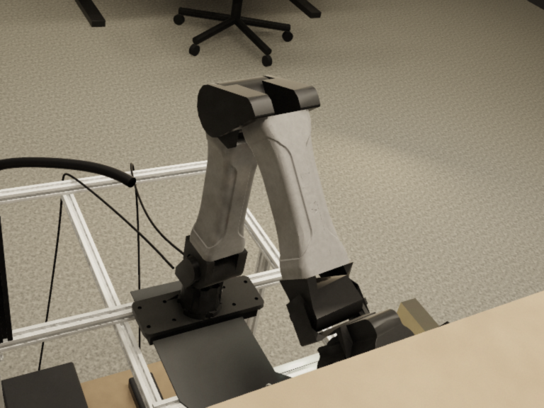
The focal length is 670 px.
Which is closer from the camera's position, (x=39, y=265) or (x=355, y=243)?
(x=39, y=265)

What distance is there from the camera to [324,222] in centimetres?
73.8

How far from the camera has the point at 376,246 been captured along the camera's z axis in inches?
93.35

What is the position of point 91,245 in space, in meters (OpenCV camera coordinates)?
(-0.318, 0.073, 1.178)

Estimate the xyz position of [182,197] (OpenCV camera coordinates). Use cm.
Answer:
(-32.2, -2.4, 241.1)

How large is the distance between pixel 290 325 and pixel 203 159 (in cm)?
88.5

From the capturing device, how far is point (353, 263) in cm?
227.5

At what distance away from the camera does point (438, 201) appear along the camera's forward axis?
266.0cm

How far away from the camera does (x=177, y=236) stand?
223.9 cm

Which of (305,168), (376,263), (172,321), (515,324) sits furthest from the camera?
(376,263)

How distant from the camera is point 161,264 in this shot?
6.953ft

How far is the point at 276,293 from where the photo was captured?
210.0cm

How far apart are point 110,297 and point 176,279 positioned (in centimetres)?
99.0

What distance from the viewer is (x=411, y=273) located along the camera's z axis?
228.6cm

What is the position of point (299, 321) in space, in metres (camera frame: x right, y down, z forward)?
(0.031, 0.129, 0.735)

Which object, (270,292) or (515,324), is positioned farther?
(270,292)

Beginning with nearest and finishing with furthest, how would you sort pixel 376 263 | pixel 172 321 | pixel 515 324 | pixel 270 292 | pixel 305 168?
pixel 515 324 < pixel 305 168 < pixel 172 321 < pixel 270 292 < pixel 376 263

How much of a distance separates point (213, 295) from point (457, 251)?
1.615m

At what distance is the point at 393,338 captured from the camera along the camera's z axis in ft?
2.199

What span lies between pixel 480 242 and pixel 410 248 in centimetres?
29.8

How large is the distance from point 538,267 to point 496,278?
0.205m

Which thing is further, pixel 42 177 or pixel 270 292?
pixel 42 177

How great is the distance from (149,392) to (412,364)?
0.576 meters
